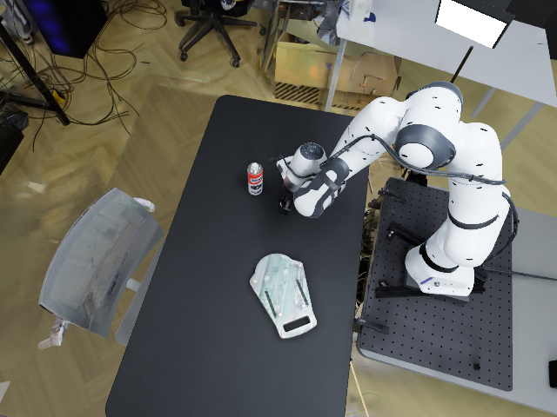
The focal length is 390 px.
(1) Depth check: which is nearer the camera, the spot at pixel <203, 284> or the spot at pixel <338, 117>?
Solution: The spot at pixel <203, 284>, it seems.
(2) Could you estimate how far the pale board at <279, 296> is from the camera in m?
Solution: It's 1.27 m away.
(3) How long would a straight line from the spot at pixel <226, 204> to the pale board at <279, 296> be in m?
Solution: approx 0.40 m
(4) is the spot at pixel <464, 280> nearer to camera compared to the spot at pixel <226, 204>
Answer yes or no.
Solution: yes
